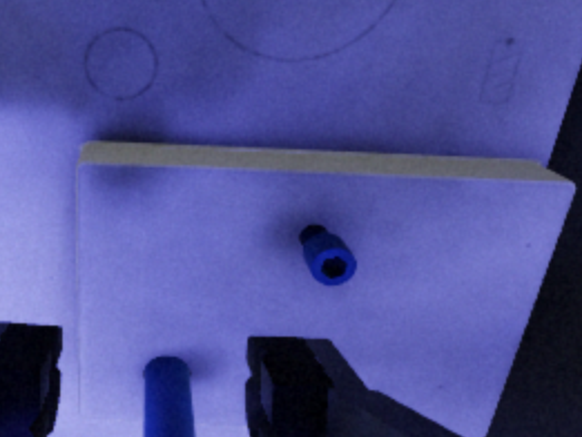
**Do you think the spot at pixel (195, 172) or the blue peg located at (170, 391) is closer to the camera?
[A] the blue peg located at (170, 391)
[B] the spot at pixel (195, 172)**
B

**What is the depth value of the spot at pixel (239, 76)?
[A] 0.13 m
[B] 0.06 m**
A

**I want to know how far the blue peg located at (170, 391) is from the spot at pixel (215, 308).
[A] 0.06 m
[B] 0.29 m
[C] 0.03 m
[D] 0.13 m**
C

